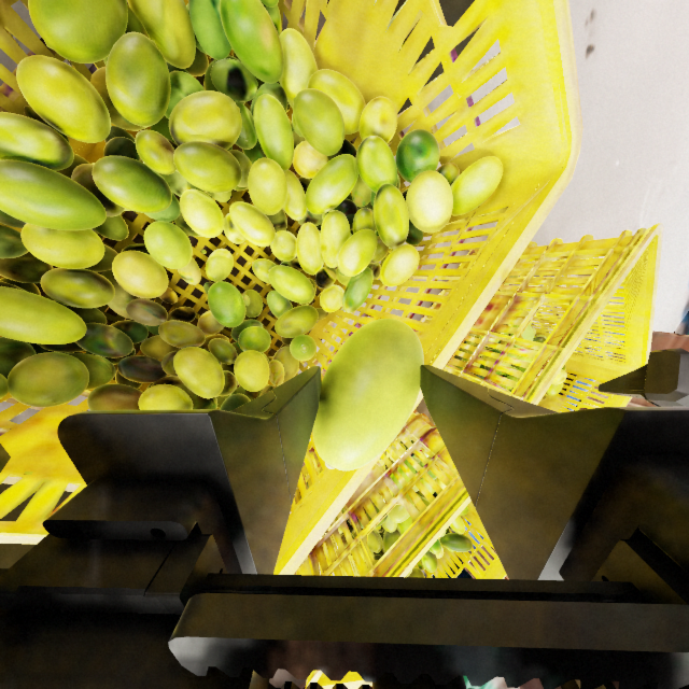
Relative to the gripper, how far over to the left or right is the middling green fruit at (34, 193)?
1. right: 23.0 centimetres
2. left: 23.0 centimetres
2
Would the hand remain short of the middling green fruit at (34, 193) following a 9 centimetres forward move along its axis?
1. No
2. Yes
1
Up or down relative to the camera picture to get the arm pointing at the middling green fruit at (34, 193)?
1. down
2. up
2
